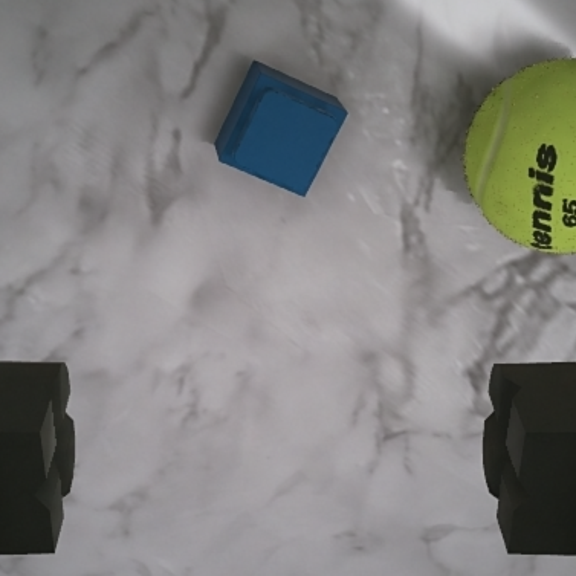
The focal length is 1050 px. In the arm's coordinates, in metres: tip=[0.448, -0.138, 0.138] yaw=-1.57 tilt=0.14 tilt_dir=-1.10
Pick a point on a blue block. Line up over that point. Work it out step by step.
Blue block: at (266, 126)
Going straight down, the gripper lands at: (180, 40)
Error right in the picture ≈ 0.025 m
Error up in the picture ≈ -0.022 m
Picture right, in the arm's axes = (cos(yaw), sin(yaw)) = (cos(-1.57), sin(-1.57)) = (0.001, -1.000)
Picture up, in the arm's axes = (-sin(yaw), cos(yaw)) = (1.000, 0.001)
Move = error right × picture right + error up × picture up = 0.025 × (0.001, -1.000) + (-0.022) × (1.000, 0.001) = (-0.022, -0.025) m
Target = tip + move = (0.448, -0.138) + (-0.022, -0.025) = (0.426, -0.163) m
Length of the move = √((-0.022)² + (-0.025)²) = 0.033 m
Already lined up (within 0.02 m)? 0.033 ≥ 0.02, so no
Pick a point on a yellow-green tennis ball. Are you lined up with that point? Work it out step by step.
Yellow-green tennis ball: at (547, 179)
Going straight down, the gripper lands at: (180, 40)
Error right in the picture ≈ 0.106 m
Error up in the picture ≈ -0.032 m
Picture right, in the arm's axes = (cos(yaw), sin(yaw)) = (cos(-1.57), sin(-1.57)) = (0.001, -1.000)
Picture up, in the arm's axes = (-sin(yaw), cos(yaw)) = (1.000, 0.001)
Move = error right × picture right + error up × picture up = 0.106 × (0.001, -1.000) + (-0.032) × (1.000, 0.001) = (-0.032, -0.106) m
Target = tip + move = (0.448, -0.138) + (-0.032, -0.106) = (0.416, -0.244) m
Length of the move = √((-0.032)² + (-0.106)²) = 0.111 m
Lined up (within 0.02 m)? 0.111 ≥ 0.02, so no
